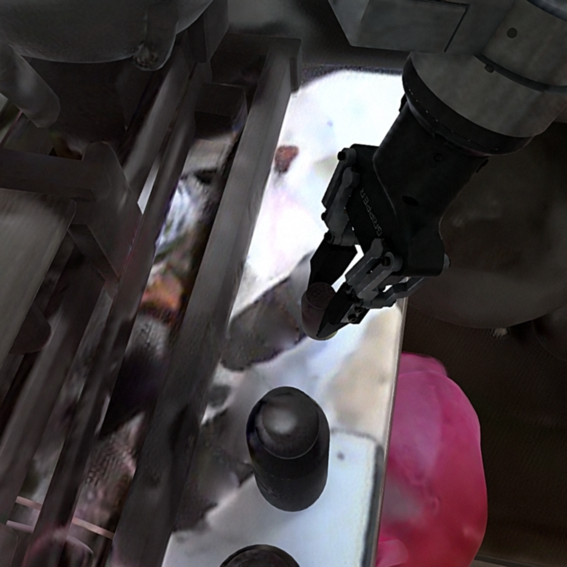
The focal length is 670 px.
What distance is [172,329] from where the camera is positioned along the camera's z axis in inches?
18.57

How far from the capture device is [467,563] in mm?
733

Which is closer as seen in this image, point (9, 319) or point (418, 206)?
point (9, 319)

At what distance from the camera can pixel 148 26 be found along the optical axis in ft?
1.198

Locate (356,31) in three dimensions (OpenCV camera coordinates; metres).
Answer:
(0.027, -0.093, 0.245)

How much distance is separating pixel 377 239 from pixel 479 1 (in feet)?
0.444

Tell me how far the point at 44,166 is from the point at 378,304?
208mm

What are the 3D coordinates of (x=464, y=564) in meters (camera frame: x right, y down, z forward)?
(0.199, 0.308, 0.729)

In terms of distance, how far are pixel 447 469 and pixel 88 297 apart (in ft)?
1.576

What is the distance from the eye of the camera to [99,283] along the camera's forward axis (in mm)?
414

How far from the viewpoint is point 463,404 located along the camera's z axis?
78.9cm

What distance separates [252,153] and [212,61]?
135 millimetres

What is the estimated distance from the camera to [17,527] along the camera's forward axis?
37.3 centimetres

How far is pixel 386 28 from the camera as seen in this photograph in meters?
0.246

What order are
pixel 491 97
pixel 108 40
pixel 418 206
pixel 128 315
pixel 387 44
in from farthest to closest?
1. pixel 128 315
2. pixel 108 40
3. pixel 418 206
4. pixel 491 97
5. pixel 387 44

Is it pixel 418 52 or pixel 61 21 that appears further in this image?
pixel 61 21

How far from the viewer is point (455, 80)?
278mm
